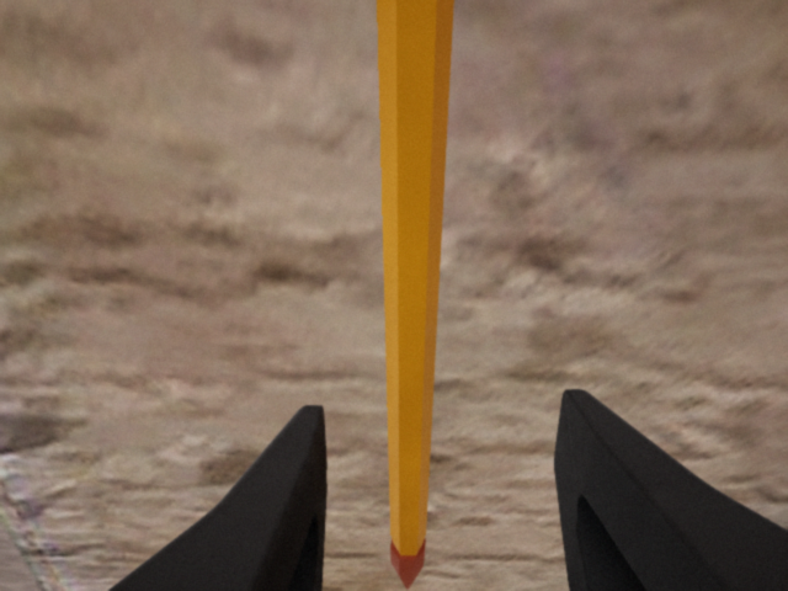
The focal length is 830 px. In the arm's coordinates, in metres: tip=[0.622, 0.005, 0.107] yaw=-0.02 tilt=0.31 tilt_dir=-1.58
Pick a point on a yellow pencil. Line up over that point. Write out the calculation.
Yellow pencil: at (411, 362)
Going straight down, the gripper lands at: (436, 335)
Gap right in the picture: about -0.004 m
Gap up in the picture: about 0.003 m
Picture right, in the arm's axes = (cos(yaw), sin(yaw)) = (cos(-0.02), sin(-0.02)) = (1.000, -0.020)
Picture up, in the arm's axes = (-sin(yaw), cos(yaw)) = (0.020, 1.000)
Move = gap right * picture right + gap up * picture up = -0.004 * (1.000, -0.020) + 0.003 * (0.020, 1.000) = (-0.004, 0.003) m
New position = tip + move = (0.622, 0.005) + (-0.004, 0.003) = (0.618, 0.008) m
Distance to move = sqrt((-0.004)^2 + 0.003^2) = 0.005 m
Lined up already (within 0.02 m)? 0.005 < 0.02, so yes
